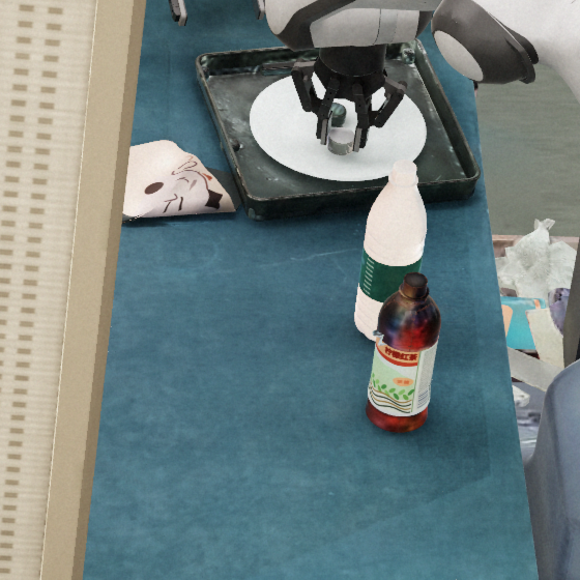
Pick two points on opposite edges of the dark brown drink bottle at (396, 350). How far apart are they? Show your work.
Real span ≈ 6.4 cm
Edge pixels: (375, 347), (434, 356)
Apparent span = sqrt((434 - 375)^2 + (356 - 347)^2) = 60 px
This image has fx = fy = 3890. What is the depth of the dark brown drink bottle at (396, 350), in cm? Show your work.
Distance from the camera = focal length * real span / apparent span = 3890 * 6.4 / 60 = 414.9 cm
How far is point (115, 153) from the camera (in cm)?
321.0
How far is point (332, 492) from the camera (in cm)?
408.0
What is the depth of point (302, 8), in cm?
416.7
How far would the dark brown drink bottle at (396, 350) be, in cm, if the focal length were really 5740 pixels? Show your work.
Distance from the camera = focal length * real span / apparent span = 5740 * 6.4 / 60 = 612.3 cm
